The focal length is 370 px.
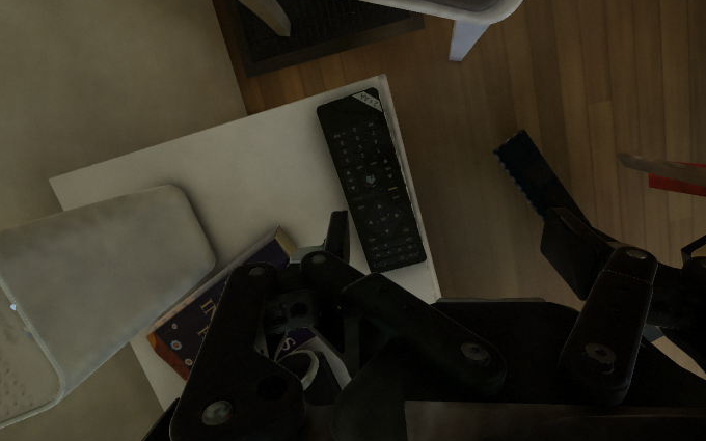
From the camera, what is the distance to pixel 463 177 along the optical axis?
0.947 m

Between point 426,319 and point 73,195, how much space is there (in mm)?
433

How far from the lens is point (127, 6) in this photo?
609mm

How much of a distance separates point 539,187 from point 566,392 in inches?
32.49

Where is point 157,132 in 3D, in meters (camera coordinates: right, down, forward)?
(-0.324, -0.147, 0.618)

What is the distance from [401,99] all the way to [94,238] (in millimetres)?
792

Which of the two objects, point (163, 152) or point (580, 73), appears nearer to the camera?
point (163, 152)

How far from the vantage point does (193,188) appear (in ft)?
1.209

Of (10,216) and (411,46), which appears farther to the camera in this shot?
(411,46)

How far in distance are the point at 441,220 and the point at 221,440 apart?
0.959 metres

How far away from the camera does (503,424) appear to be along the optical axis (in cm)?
6.4

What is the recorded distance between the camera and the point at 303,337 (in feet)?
1.207

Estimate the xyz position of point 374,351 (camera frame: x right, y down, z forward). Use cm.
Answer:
(0.6, 3.7, 10.5)

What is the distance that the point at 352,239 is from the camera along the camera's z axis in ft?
1.189

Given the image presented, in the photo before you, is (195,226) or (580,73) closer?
(195,226)

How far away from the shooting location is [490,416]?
0.213 ft

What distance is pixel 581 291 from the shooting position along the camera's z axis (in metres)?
0.129
